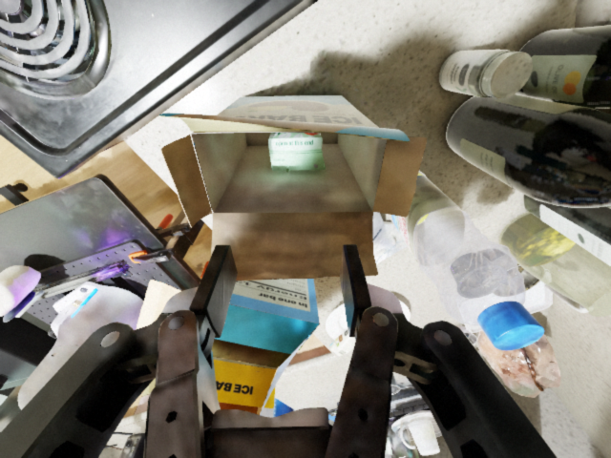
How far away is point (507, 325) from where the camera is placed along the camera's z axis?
0.21m

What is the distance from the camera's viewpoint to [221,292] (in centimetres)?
10.6

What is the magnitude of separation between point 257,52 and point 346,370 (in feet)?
3.00

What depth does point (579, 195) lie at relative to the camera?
0.716ft

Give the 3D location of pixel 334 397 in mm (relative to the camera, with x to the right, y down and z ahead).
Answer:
(117, 678, 970)

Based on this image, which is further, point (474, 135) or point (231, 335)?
point (474, 135)

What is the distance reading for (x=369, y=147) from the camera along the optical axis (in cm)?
21.7

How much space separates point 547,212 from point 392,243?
0.25 metres

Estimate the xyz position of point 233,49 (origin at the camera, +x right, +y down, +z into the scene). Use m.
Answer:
(-0.079, -0.197, 0.264)

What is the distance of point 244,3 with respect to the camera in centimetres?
24.7

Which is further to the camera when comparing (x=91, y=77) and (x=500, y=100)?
(x=500, y=100)

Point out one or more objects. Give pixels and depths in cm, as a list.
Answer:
- plastic bottle (453, 264): 24.5 cm
- ice bar box (299, 237): 20.1 cm
- small spice jar (463, 68): 28.3 cm

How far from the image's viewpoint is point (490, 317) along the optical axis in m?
0.22

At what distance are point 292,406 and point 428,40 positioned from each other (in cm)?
122.6

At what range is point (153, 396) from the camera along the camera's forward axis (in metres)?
0.06

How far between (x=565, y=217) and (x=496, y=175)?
0.656 feet

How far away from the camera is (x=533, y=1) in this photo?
29.1 centimetres

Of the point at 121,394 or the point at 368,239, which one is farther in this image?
the point at 368,239
